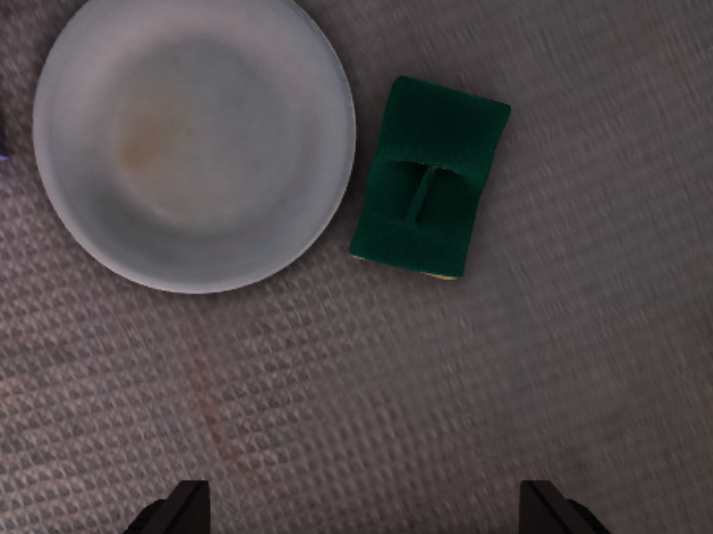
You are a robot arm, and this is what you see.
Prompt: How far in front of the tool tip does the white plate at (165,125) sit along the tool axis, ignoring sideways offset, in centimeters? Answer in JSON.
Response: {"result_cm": 15.8}

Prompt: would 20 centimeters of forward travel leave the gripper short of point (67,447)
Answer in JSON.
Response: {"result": false}

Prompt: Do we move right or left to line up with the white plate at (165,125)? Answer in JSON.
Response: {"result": "left"}

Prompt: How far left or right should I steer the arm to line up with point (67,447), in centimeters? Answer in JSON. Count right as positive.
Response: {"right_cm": -17.3}

